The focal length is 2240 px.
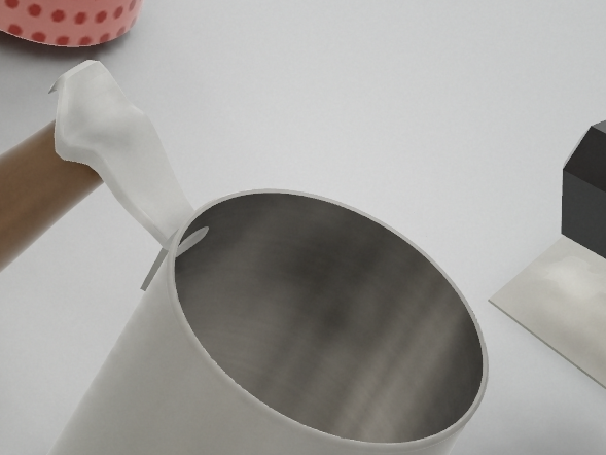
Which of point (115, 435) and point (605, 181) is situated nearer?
point (115, 435)

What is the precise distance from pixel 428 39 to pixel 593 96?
0.059 m

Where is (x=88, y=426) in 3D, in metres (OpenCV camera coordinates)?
(-0.046, 0.042, 0.476)

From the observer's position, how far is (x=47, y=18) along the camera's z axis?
0.619 m

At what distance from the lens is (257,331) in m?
0.517

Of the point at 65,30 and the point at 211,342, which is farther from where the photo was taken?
the point at 65,30

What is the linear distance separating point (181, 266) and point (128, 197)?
25mm

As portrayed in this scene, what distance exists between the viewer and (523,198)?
672 millimetres

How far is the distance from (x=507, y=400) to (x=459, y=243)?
0.195 feet

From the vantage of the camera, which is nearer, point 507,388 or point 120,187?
point 120,187

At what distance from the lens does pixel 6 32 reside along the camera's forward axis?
622mm

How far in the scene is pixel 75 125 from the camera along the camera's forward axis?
46.9 centimetres

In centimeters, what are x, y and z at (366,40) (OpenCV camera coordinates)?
(2.0, -5.8, 69.9)

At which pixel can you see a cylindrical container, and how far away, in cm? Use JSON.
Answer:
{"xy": [283, 385], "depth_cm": 52.8}

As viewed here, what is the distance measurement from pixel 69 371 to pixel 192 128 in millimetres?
110

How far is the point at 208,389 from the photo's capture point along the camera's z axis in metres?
0.440

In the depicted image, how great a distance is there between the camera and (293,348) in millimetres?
519

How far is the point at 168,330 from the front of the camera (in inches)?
17.63
